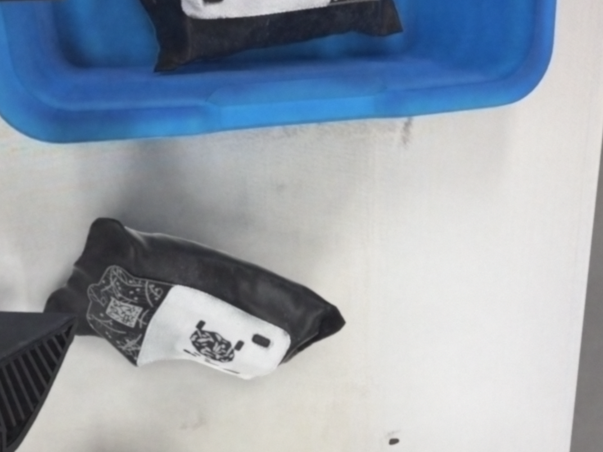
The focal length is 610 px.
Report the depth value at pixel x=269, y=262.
It's roughly 338 millimeters from the lens.
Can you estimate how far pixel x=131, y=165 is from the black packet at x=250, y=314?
95 millimeters or so.
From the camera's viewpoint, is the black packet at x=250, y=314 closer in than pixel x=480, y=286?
yes
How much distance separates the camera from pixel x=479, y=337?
398 millimeters.
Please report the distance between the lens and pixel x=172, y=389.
Roughly 334 millimeters from the viewpoint.
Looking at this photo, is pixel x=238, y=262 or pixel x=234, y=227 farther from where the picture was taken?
That's pixel x=234, y=227.
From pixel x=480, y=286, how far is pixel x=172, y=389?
I get 199 millimeters.
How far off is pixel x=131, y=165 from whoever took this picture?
It's about 302 millimeters away.
